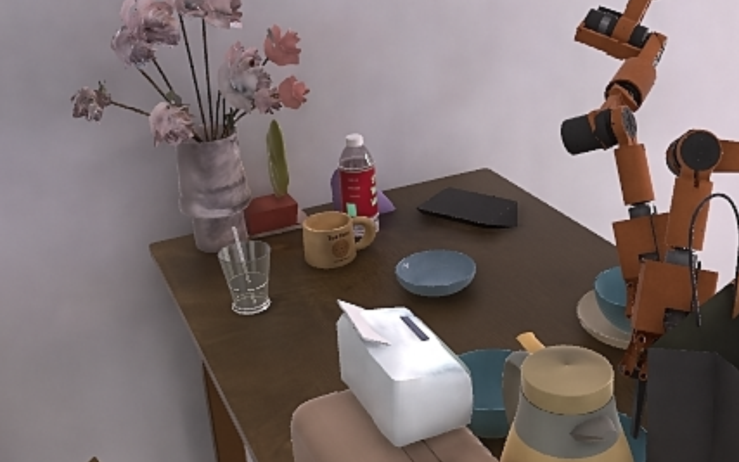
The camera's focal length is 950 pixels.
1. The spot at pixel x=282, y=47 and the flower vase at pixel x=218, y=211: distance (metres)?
0.33 meters
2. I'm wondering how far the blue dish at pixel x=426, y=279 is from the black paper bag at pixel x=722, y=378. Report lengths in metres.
0.88 meters
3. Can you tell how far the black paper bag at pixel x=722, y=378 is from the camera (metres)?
0.80 meters
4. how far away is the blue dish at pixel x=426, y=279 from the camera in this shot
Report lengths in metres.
1.65 meters
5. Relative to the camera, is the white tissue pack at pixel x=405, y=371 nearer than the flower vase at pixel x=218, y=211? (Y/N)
Y
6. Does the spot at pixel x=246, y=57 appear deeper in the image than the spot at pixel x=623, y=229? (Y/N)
Y
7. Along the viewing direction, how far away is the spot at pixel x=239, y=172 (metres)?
1.79 meters
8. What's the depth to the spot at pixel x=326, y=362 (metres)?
1.44 meters
